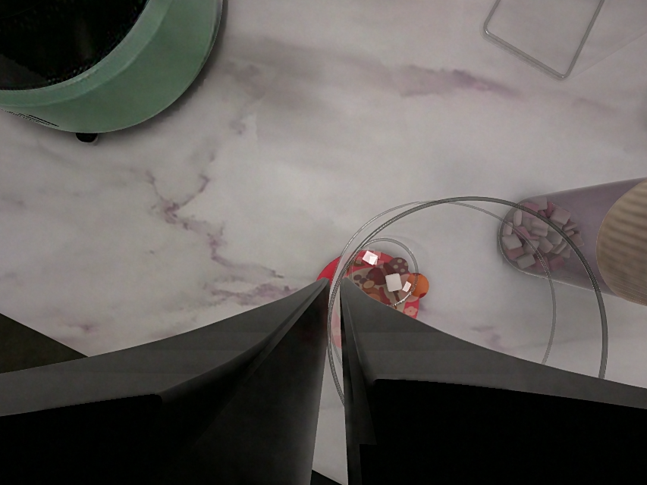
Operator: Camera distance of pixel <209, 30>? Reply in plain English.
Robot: The depth is 24.0 cm.
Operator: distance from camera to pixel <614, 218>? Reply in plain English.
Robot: The depth is 12.6 cm.
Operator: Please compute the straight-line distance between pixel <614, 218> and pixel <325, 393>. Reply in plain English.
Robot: Around 28.3 cm, point to point.
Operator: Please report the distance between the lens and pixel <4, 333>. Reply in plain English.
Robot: Pixel <4, 333> sits about 114.9 cm away.
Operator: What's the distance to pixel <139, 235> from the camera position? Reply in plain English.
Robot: The depth is 28.2 cm.
